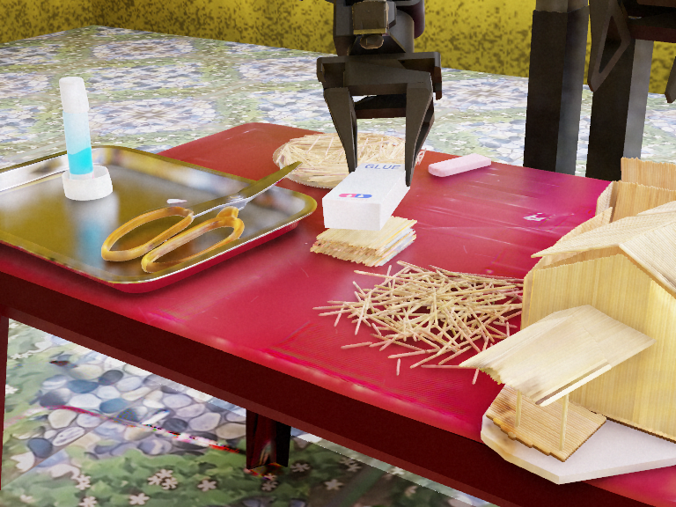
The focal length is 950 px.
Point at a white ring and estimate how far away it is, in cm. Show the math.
Pixel: (74, 193)
Endpoints: (64, 187), (110, 179)
Apparent span = sqrt((110 - 64)^2 + (187 - 179)^2) = 47 px
Actual span ≈ 4.2 cm
Depth = focal length * actual span / apparent span = 950 * 4.2 / 47 = 84.9 cm
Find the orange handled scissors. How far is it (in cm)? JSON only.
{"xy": [227, 208], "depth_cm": 79.4}
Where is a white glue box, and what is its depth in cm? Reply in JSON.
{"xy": [358, 207], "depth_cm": 70.0}
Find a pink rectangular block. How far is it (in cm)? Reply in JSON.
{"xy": [468, 160], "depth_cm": 94.3}
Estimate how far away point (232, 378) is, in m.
0.623
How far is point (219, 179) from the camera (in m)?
0.876
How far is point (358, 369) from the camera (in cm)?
58.5
